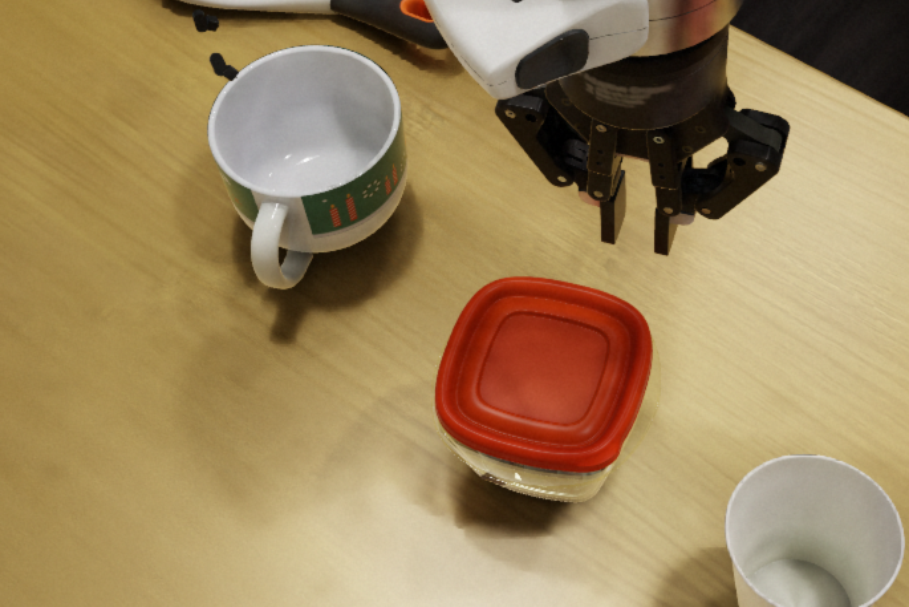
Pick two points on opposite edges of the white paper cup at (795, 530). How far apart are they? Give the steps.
Real size ≈ 8.8 cm
Edges: (724, 530), (903, 530)
Size in pixels = 903 - 724 = 179 px
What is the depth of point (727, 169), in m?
0.749
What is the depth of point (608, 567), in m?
0.913
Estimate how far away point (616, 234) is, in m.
0.810
